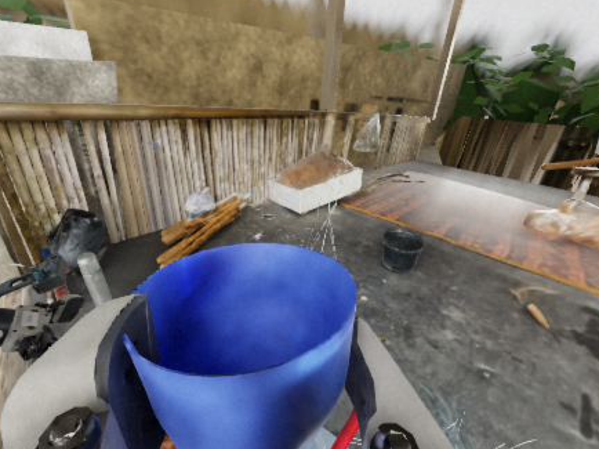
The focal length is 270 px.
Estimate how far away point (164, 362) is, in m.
0.100
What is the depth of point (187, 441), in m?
0.064
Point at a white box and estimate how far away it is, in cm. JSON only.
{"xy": [302, 196], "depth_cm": 142.0}
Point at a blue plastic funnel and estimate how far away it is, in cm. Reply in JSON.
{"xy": [244, 337], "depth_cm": 12.9}
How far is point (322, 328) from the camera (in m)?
0.115
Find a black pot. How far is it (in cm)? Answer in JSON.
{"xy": [405, 243], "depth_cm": 107.2}
